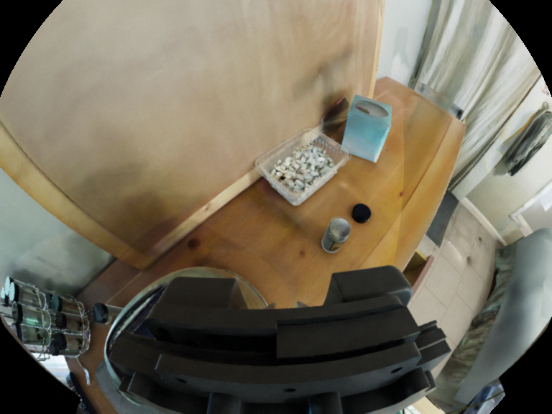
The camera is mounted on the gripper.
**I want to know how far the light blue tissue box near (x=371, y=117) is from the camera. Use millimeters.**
419mm, roughly.

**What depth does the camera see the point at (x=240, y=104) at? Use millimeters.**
That's 325mm.

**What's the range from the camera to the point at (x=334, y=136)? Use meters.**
The camera is 0.571m from the point at (x=334, y=136).

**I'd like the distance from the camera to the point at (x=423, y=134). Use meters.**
It's roughly 0.576m from the lens.

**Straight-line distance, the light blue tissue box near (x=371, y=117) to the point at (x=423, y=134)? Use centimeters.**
roughly 35.2cm

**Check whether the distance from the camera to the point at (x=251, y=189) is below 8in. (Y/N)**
N

